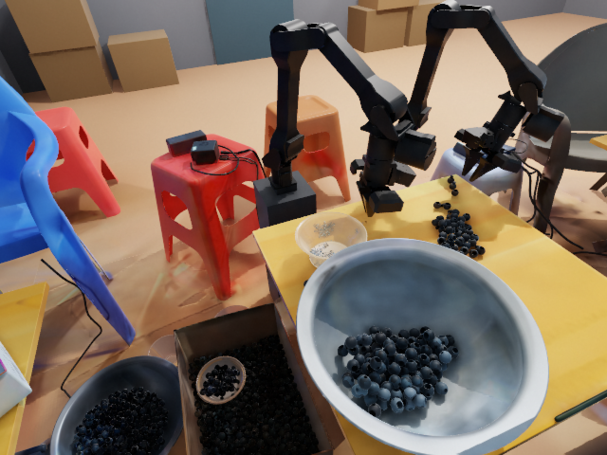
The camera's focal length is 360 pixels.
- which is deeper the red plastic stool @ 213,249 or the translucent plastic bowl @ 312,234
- the red plastic stool
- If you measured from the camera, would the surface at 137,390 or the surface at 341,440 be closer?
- the surface at 341,440
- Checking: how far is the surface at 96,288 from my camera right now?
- around 1048 millimeters
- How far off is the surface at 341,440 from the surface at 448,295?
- around 400 millimeters
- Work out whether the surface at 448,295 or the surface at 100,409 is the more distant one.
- the surface at 100,409
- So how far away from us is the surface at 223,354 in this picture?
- around 1091 millimeters
